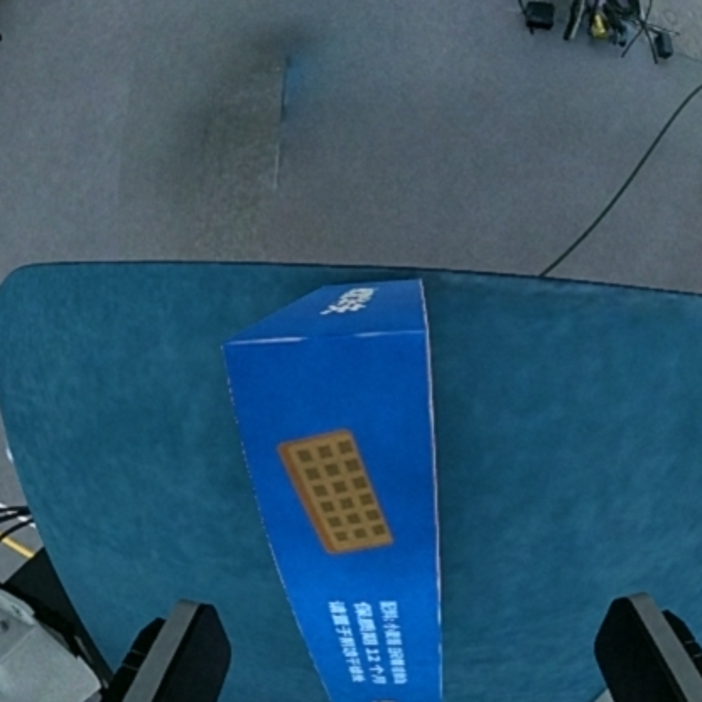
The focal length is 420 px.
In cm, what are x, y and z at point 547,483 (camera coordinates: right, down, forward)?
(9.5, 6.7, 18.3)

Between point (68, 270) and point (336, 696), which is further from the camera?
point (68, 270)

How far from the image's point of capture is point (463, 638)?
21.8 cm

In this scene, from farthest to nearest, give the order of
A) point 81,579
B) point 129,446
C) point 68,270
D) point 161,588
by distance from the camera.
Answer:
1. point 81,579
2. point 161,588
3. point 129,446
4. point 68,270

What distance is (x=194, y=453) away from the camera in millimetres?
208

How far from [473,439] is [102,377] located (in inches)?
7.86

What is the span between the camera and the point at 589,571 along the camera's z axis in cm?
19.3

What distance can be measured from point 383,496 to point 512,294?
11.3cm

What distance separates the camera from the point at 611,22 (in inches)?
24.36

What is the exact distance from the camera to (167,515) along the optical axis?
0.736 feet

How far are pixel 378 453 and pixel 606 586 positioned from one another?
22.5 cm

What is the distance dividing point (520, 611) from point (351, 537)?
19.3 centimetres

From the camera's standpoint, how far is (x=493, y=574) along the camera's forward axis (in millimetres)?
201

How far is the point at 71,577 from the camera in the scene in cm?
27.1

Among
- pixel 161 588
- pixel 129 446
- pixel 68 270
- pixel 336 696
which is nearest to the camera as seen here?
pixel 336 696

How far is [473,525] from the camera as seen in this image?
7.66 inches

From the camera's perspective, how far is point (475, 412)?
0.589ft

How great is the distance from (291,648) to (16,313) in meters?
0.289

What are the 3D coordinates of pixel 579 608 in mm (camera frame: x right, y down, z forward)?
(139, 167, 202)

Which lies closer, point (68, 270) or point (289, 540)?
point (289, 540)

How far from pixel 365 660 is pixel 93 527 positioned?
23.4 centimetres

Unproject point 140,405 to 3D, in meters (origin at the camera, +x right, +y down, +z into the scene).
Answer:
(-0.115, 0.030, 0.207)

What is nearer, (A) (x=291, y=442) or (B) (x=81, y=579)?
(A) (x=291, y=442)
